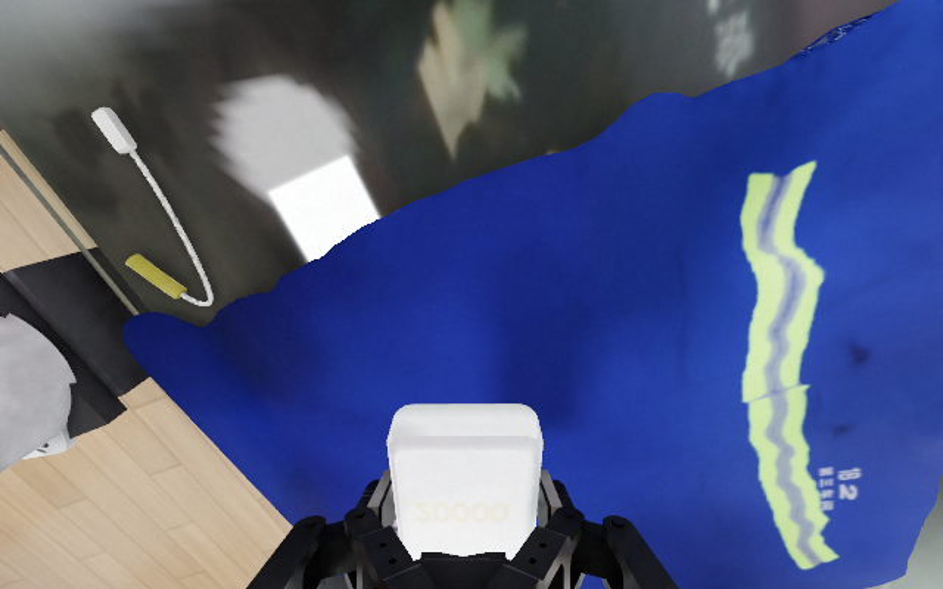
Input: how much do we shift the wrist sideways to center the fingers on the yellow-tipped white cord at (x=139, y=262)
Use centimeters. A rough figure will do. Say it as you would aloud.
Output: twenty-seven centimetres to the left
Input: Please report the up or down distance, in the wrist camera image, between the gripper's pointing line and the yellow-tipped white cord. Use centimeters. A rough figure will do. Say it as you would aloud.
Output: thirteen centimetres up
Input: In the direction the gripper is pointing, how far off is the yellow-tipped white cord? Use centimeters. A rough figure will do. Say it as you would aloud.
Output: ten centimetres
